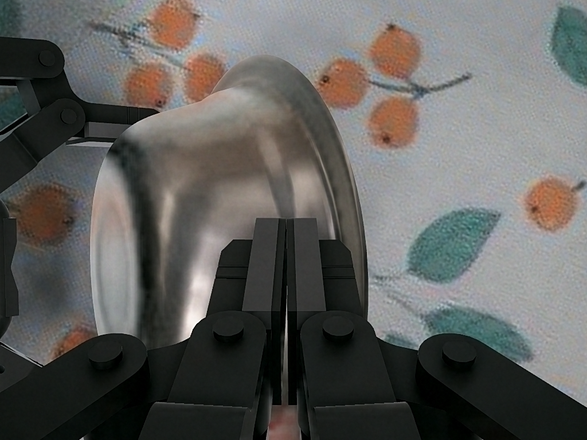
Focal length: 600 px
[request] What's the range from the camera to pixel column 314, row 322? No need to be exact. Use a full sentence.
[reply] In this image, the depth of pixel column 314, row 322 is roughly 4 inches.
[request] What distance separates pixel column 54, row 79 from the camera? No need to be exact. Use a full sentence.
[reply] The picture puts pixel column 54, row 79 at a depth of 8 inches.
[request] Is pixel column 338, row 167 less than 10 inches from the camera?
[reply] yep
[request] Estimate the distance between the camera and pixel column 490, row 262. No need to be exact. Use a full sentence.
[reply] In this image, the depth of pixel column 490, row 262 is roughly 10 inches.
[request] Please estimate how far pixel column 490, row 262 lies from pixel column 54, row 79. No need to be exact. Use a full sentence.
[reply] The estimated distance from pixel column 54, row 79 to pixel column 490, row 262 is 7 inches.
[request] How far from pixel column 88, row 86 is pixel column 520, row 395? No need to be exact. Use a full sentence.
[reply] The vector from pixel column 520, row 395 to pixel column 88, row 86 has a length of 9 inches.
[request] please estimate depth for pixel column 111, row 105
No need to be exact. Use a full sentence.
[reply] The camera sees pixel column 111, row 105 at a depth of 8 inches.
